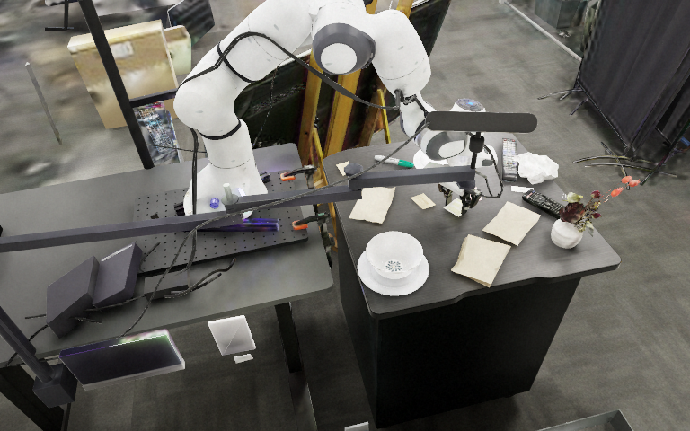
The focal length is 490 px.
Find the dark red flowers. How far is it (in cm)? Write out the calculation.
Location: (570, 211)
Edge pixels: (567, 203), (600, 215)
Size in pixels = sqrt((600 - 567)^2 + (215 - 203)^2) = 35 px
Physical size: about 9.4 cm
Distance from the camera = focal length * physical size / size in pixels = 490 * 9.4 / 35 = 131.6 cm
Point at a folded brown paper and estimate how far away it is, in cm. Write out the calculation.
Location: (480, 258)
Edge pixels: (460, 249), (500, 266)
Size in pixels = sqrt((500 - 460)^2 + (266 - 249)^2) = 43 px
Physical size: about 11.2 cm
Distance from the camera = focal length * physical size / size in pixels = 490 * 11.2 / 43 = 127.6 cm
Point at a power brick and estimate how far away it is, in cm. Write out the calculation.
Location: (73, 295)
Edge pixels: (46, 318), (96, 276)
Size in pixels = sqrt((96 - 46)^2 + (318 - 276)^2) = 65 px
Physical size: about 14.4 cm
Distance from the camera = focal length * physical size / size in pixels = 490 * 14.4 / 65 = 108.6 cm
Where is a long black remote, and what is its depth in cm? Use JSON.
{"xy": [509, 144], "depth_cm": 164.5}
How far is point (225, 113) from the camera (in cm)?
106.8
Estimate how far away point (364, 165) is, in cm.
163.1
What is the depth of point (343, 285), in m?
1.973
